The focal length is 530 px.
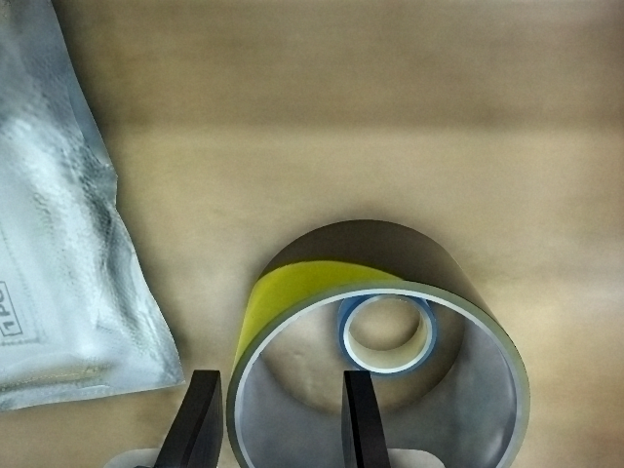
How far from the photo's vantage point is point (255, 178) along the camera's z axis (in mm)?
182

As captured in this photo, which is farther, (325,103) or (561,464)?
(561,464)

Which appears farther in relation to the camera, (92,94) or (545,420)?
(545,420)

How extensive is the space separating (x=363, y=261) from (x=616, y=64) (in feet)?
0.35

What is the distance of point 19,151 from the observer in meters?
0.16

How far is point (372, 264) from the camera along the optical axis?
0.15 meters

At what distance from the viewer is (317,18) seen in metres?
0.17

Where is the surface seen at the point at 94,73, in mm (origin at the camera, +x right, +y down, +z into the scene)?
(-70, -51, 171)

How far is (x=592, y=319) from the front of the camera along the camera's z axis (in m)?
0.20

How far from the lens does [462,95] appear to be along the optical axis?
0.570 ft

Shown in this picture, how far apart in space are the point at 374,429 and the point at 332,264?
4.9cm

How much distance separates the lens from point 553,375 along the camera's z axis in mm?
208

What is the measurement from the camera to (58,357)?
0.18 m

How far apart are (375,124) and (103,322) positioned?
0.374 ft

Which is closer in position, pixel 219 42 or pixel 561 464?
pixel 219 42

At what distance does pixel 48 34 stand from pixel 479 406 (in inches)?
6.96

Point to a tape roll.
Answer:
[463, 427]

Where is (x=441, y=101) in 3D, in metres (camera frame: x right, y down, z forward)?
(0.042, -0.043, 0.175)
